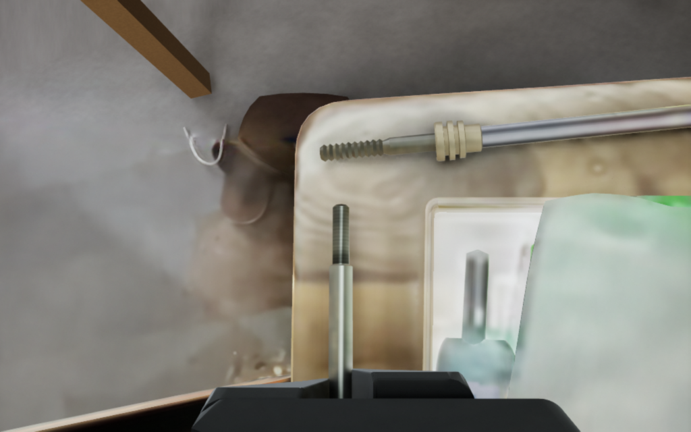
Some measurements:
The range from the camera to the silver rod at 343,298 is 7.4 inches.
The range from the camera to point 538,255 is 6.8 inches.
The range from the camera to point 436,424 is 4.1 inches.
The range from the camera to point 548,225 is 6.8 inches.
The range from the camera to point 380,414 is 4.2 inches.
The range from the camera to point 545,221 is 6.9 inches.
